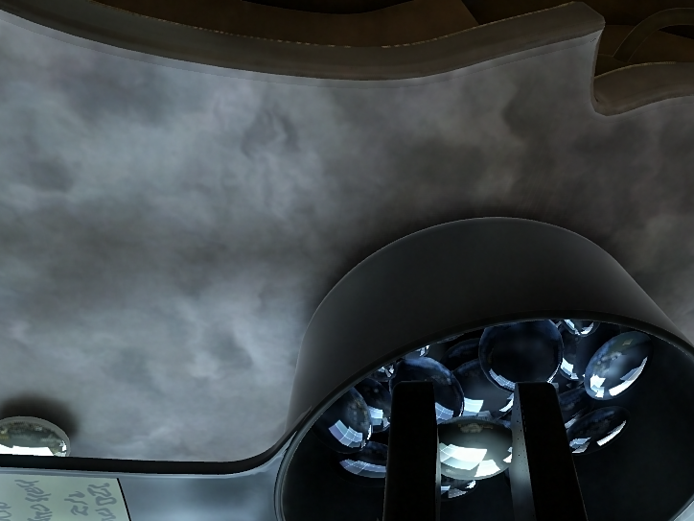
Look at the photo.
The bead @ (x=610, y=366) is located 3.5 cm from the end effector's fingertips.
